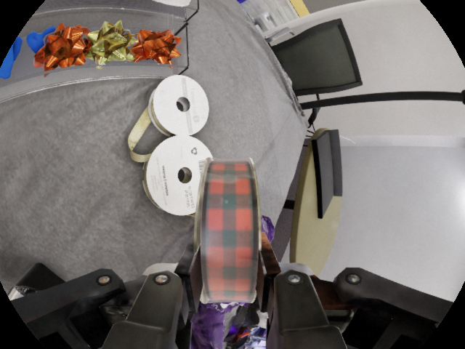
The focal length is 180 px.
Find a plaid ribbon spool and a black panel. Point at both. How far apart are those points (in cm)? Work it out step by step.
Plaid ribbon spool: at (232, 255), depth ≈ 6.8 cm
Black panel: at (324, 145), depth ≈ 68.7 cm
Difference across the image ≈ 42.9 cm
Depth difference = 68.7 - 6.8 = 61.9 cm
Distance = √(difference across the image² + depth difference²) = √(42.9² + 61.9²) = 75.3 cm
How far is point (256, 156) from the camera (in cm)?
34.5
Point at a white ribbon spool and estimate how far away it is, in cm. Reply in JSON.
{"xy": [171, 86], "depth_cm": 19.0}
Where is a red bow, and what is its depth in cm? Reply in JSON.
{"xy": [81, 48], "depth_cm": 9.6}
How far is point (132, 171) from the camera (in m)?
0.181
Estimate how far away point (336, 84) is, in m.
0.875
